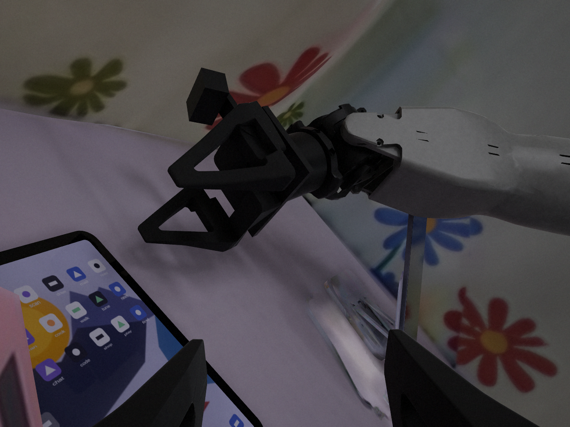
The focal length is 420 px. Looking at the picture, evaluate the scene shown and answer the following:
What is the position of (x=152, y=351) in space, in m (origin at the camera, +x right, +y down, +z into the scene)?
(-0.089, 0.092, 0.281)

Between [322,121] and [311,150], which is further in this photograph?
[322,121]

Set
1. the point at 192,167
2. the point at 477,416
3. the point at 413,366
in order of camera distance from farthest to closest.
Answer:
the point at 192,167 → the point at 413,366 → the point at 477,416

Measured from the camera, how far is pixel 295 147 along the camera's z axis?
12.58 inches

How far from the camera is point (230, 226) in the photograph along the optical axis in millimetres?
366

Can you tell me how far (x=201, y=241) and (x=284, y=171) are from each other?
0.341 ft

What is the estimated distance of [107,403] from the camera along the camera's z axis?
9.15 inches

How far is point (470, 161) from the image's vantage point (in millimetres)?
404

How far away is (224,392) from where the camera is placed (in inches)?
11.85

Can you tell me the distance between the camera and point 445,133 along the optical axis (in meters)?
0.410

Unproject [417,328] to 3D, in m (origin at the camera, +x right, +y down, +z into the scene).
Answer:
(0.197, 0.172, 0.628)

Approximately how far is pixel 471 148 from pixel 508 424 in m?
0.390

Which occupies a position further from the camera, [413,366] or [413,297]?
[413,297]

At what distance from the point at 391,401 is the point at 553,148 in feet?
1.382

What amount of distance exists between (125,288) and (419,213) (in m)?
0.312

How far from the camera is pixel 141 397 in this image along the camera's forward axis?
7.5 centimetres

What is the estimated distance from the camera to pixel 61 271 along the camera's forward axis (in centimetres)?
27.4

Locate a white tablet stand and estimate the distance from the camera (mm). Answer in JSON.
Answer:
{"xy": [363, 305], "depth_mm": 622}
